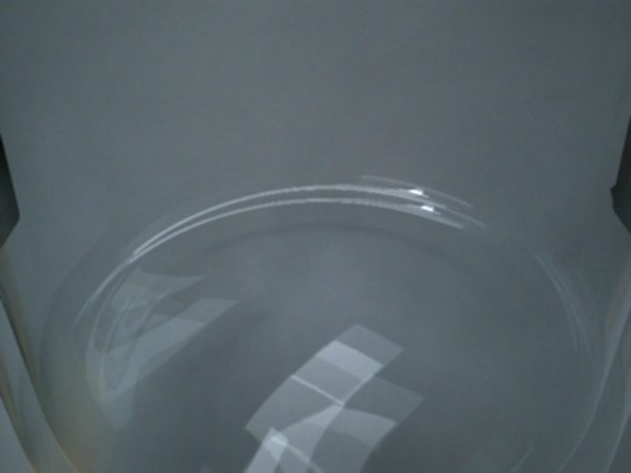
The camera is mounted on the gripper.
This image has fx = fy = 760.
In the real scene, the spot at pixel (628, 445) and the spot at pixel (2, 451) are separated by 9.2 cm, point to point.
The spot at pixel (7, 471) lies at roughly 11.3 cm from the camera.
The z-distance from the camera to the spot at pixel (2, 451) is 11.6 cm.
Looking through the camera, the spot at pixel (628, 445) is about 10.5 cm away.
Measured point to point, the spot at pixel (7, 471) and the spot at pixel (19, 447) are 0.4 cm apart.
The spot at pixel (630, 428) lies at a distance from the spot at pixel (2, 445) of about 9.3 cm.
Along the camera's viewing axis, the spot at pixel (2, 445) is 11.7 cm out.
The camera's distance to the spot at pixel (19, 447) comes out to 11.6 cm.
